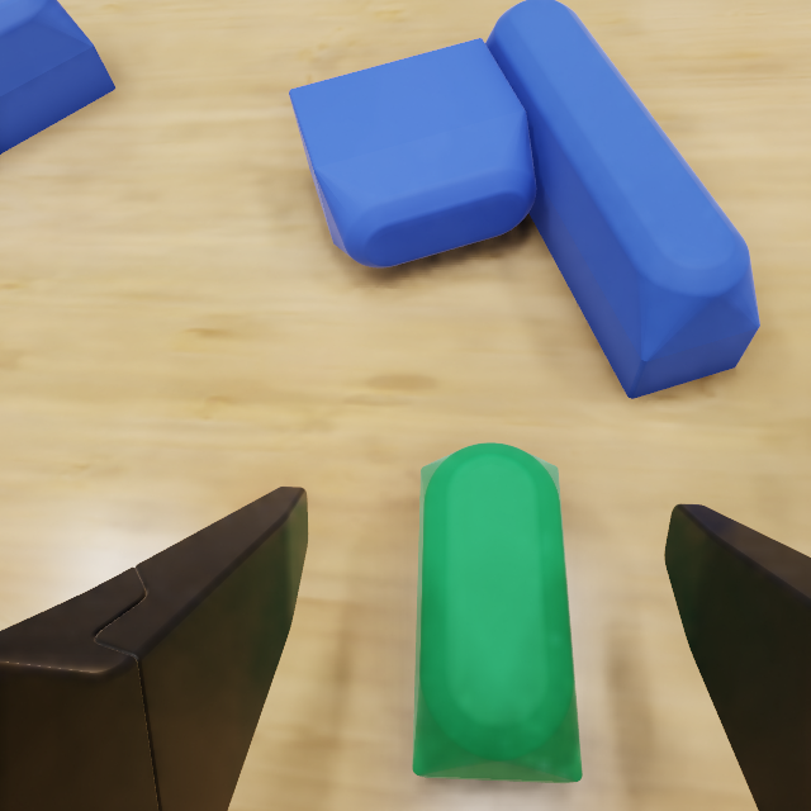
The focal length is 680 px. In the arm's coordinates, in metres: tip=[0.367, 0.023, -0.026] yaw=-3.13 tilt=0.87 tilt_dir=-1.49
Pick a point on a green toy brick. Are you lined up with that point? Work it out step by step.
Green toy brick: pixel (503, 523)
Spot straight below the gripper: (484, 563)
Error right in the image ≈ 0.003 m
Error up in the image ≈ 0.008 m
Image right, in the arm's axes = (cos(yaw), sin(yaw)) = (cos(-3.13), sin(-3.13)) = (-1.000, -0.012)
Image up, in the arm's axes = (-sin(yaw), cos(yaw)) = (0.012, -1.000)
Move = error right × image right + error up × image up = 0.003 × (-1.000, -0.012) + 0.008 × (0.012, -1.000) = (-0.003, -0.008) m
Target = tip + move = (0.367, 0.023) + (-0.003, -0.008) = (0.364, 0.015) m
Length of the move = √((-0.003)² + (-0.008)²) = 0.009 m
Lined up (within 0.02 m)? 0.009 < 0.02, so yes
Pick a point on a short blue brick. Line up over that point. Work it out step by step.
Short blue brick: pixel (458, 175)
Spot straight below the gripper: (484, 563)
Error right in the image ≈ -0.007 m
Error up in the image ≈ 0.113 m
Image right, in the arm's axes = (cos(yaw), sin(yaw)) = (cos(-3.13), sin(-3.13)) = (-1.000, -0.012)
Image up, in the arm's axes = (-sin(yaw), cos(yaw)) = (0.012, -1.000)
Move = error right × image right + error up × image up = -0.007 × (-1.000, -0.012) + 0.113 × (0.012, -1.000) = (0.008, -0.113) m
Target = tip + move = (0.367, 0.023) + (0.008, -0.113) = (0.375, -0.090) m
Length of the move = √(0.008² + (-0.113)²) = 0.113 m
Lined up before moving (within 0.02 m)? 0.113 ≥ 0.02, so no
